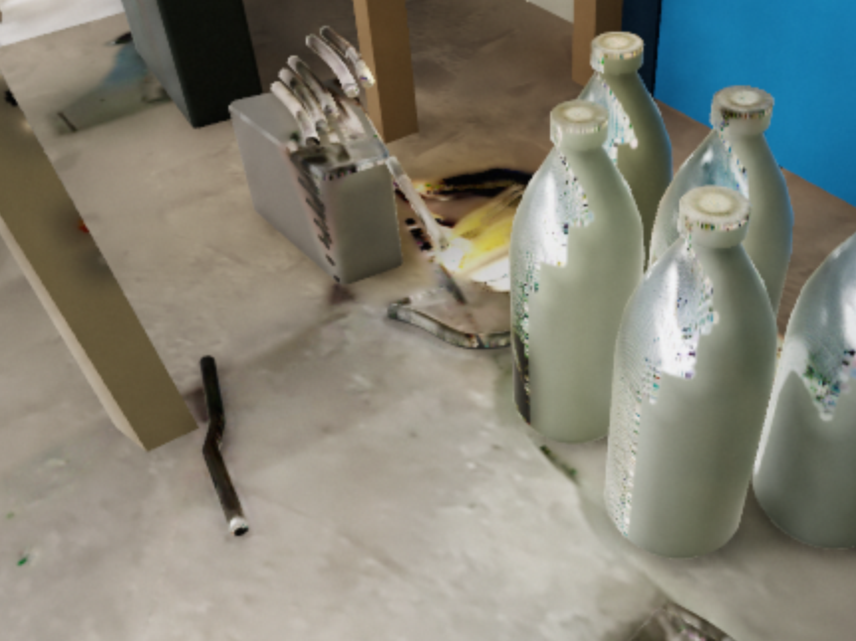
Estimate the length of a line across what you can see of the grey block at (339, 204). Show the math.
Real span ≈ 20.8 cm
Edges: (270, 87), (380, 273)
Apparent span = sqrt((380 - 270)^2 + (273 - 87)^2) = 216 px
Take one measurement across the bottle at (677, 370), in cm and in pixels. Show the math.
Real span ≈ 8.5 cm
Edges: (613, 366), (774, 378)
Apparent span = sqrt((774 - 613)^2 + (378 - 366)^2) = 161 px
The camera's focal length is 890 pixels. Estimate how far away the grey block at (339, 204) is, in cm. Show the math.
Depth = focal length * real span / apparent span = 890 * 20.8 / 216 = 85.7 cm
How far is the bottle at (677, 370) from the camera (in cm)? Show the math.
Depth = focal length * real span / apparent span = 890 * 8.5 / 161 = 47.0 cm
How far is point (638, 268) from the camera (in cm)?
56.4
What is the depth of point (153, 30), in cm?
105.7
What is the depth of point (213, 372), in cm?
72.2
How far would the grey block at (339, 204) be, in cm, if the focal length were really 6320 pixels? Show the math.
Depth = focal length * real span / apparent span = 6320 * 20.8 / 216 = 608.6 cm
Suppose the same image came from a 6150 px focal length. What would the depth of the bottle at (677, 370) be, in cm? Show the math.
Depth = focal length * real span / apparent span = 6150 * 8.5 / 161 = 324.7 cm
